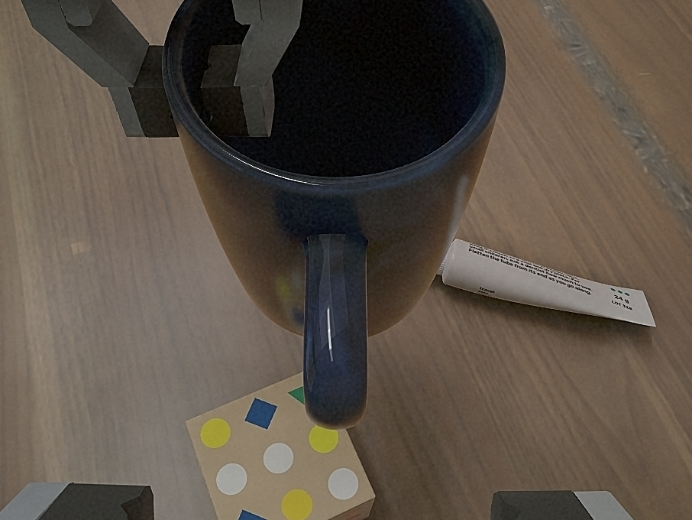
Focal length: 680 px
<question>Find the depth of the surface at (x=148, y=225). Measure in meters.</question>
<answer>0.370</answer>
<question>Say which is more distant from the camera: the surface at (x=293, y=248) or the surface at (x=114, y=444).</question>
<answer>surface at (x=114, y=444)</answer>
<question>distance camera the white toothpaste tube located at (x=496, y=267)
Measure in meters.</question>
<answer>0.335</answer>
